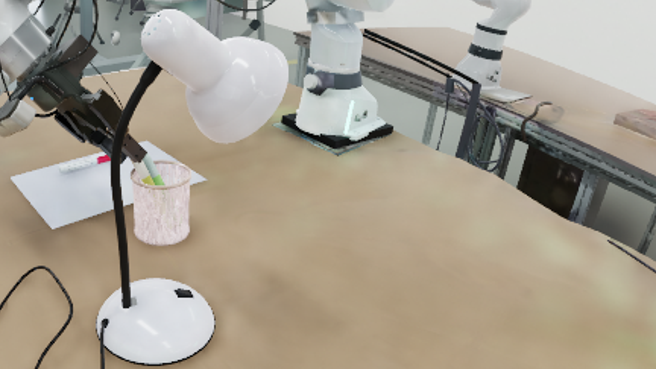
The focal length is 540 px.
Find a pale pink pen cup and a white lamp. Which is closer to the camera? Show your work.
Pale pink pen cup: pixel (145, 219), depth ≈ 74.8 cm
White lamp: pixel (175, 327), depth ≈ 58.0 cm
Comparison: 58.0 < 74.8
Answer: white lamp
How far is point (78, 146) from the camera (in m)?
1.036
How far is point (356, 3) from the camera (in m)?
0.990
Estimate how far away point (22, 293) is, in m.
0.638
